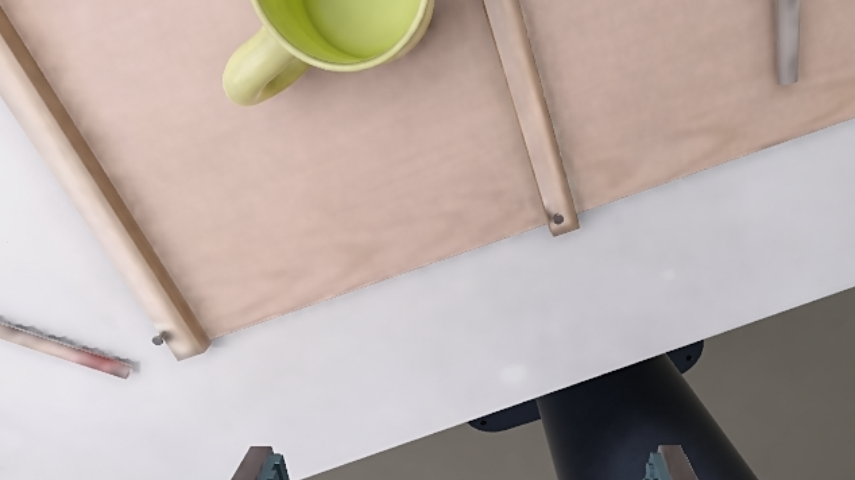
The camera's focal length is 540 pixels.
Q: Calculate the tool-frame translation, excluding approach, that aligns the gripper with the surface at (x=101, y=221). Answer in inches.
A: Go 9.3 inches left and 1.3 inches down.
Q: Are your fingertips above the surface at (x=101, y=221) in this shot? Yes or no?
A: No.
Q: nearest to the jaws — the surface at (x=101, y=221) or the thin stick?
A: Nearer: the surface at (x=101, y=221)
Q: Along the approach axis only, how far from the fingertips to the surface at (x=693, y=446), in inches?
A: 7.5 inches more.
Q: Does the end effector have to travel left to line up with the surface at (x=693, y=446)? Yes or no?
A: no
